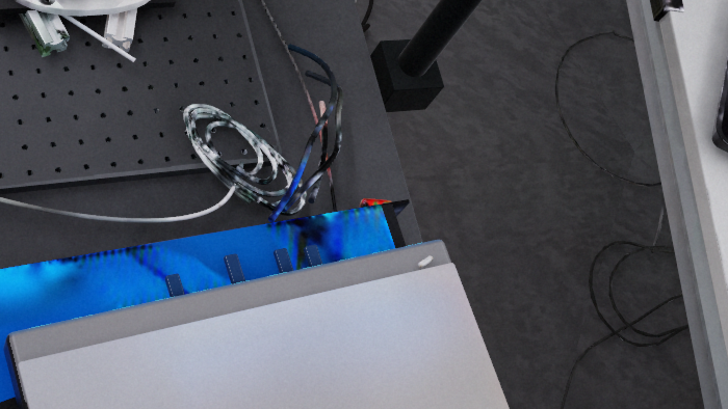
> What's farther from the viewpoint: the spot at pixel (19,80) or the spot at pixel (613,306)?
the spot at pixel (613,306)
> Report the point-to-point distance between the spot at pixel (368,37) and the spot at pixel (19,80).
47.1 inches
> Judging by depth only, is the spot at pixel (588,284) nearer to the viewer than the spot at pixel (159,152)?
no
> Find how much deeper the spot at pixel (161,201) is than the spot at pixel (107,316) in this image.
7.6 inches
